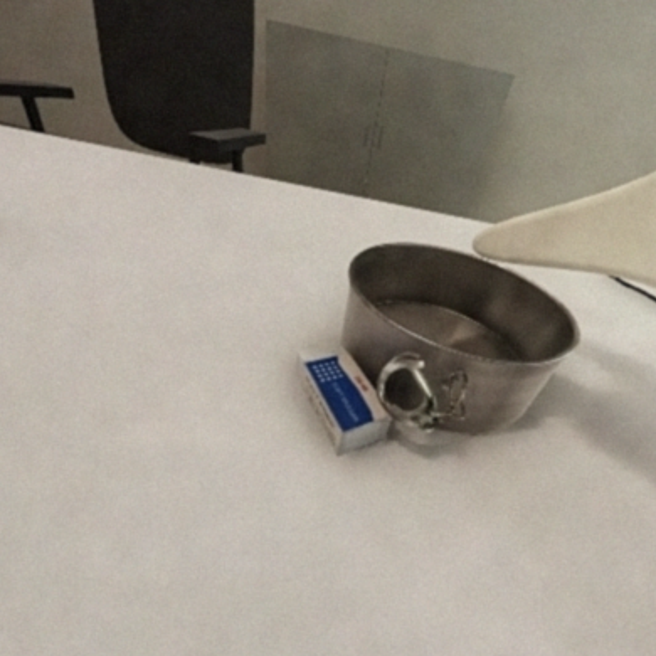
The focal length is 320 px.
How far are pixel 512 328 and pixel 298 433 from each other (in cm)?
10.1

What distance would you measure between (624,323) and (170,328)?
242mm

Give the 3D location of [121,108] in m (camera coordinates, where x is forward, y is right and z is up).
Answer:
(1.151, -0.622, 0.680)

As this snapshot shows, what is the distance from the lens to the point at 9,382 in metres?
0.101

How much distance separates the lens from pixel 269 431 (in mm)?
93

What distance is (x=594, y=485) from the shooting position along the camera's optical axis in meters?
0.085

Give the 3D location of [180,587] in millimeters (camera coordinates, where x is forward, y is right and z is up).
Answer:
(63, -27, -50)

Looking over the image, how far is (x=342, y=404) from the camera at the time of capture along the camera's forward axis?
0.289 ft

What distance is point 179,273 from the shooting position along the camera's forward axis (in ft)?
0.528

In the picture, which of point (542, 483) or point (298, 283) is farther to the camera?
point (298, 283)

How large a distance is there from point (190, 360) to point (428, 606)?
95 millimetres

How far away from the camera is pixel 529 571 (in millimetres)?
66

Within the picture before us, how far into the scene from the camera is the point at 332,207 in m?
0.283

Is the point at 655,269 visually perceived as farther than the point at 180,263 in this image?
No

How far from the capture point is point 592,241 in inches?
2.76

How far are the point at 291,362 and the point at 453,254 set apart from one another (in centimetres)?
8.5

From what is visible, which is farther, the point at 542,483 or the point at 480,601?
the point at 542,483
